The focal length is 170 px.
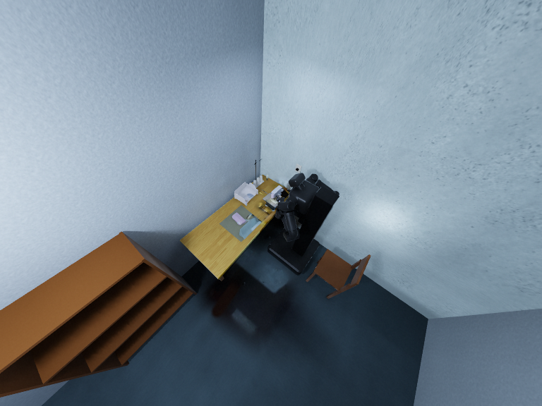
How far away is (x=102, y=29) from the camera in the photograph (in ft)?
2.392

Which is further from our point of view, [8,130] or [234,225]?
[234,225]

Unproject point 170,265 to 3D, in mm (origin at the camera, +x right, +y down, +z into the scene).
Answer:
(-1163, 722, 1989)

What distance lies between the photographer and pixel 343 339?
202.9 cm

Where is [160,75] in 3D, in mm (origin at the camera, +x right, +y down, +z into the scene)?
(-623, -718, 970)

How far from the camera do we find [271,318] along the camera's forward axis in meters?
2.107

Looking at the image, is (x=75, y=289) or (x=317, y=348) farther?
(x=317, y=348)

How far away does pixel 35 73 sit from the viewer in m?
0.661

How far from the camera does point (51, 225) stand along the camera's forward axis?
945mm

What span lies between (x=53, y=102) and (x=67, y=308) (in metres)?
1.089

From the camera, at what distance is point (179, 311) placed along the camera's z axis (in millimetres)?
2087

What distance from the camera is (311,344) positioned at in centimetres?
198.2

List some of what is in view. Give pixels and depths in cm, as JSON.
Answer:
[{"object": "overlocker machine", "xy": [272, 201], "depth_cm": 205.4}, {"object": "grey sewing mat", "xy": [228, 223], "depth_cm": 195.4}, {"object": "wooden chair", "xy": [333, 263], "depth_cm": 209.6}, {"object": "white tray", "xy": [250, 189], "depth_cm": 224.0}]

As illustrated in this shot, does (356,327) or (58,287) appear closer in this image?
(58,287)

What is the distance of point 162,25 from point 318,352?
3001 millimetres

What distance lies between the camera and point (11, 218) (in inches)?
32.01

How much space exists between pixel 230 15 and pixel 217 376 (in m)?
3.072

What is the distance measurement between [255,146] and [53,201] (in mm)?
1634
